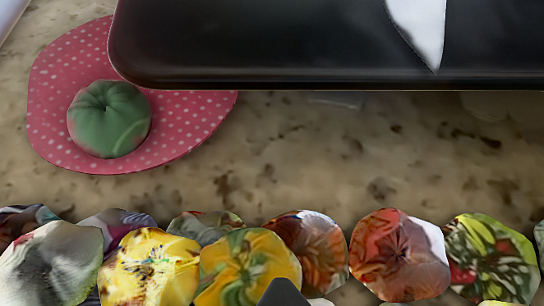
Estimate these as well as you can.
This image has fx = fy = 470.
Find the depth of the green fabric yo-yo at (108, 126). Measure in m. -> The green fabric yo-yo at (108, 126) has a depth from the camera of 0.192 m.
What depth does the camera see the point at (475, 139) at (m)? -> Relative to the camera, the point at (475, 139) sits at a depth of 0.209 m.
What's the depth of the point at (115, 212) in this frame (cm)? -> Seen from the camera, the point at (115, 212) lies at a depth of 18.0 cm.
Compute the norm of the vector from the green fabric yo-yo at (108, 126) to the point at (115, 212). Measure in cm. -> Measured in 3D, the distance from the green fabric yo-yo at (108, 126) to the point at (115, 212) is 3.7 cm.
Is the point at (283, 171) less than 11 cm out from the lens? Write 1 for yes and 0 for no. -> 0
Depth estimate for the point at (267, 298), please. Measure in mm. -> In camera coordinates, the point at (267, 298) has a depth of 105 mm.
